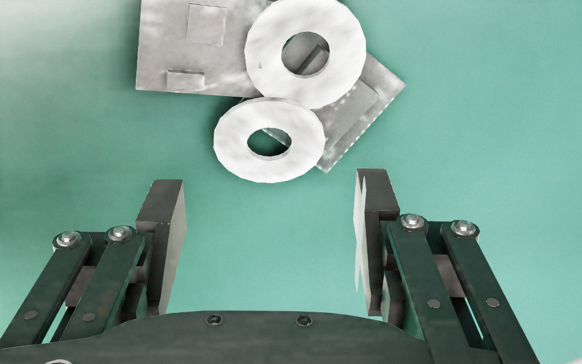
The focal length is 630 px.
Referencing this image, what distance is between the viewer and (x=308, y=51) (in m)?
0.184

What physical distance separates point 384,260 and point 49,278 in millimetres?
66

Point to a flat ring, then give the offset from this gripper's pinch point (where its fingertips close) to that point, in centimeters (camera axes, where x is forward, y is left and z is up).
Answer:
(251,117), offset (2.4, 0.6, 2.5)

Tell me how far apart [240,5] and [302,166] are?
0.179 feet

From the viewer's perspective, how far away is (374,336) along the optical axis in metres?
0.102

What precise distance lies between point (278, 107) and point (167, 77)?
3.2 cm

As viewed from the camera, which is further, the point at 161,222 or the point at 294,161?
the point at 294,161

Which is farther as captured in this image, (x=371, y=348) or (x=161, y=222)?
(x=161, y=222)

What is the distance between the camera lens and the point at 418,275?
11.5 cm

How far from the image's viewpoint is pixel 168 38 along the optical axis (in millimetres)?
169

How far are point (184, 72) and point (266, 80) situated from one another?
23 millimetres

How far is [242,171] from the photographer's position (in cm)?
20.0

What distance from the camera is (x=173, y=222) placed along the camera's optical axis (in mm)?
146

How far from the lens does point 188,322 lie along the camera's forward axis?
105mm

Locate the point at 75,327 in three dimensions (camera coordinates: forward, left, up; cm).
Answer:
(10.8, 3.7, -2.5)

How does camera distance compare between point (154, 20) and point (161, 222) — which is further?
point (154, 20)

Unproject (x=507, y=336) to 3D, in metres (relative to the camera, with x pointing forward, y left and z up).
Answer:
(0.102, -0.035, -0.025)

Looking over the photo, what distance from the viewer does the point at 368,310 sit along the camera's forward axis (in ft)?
0.429
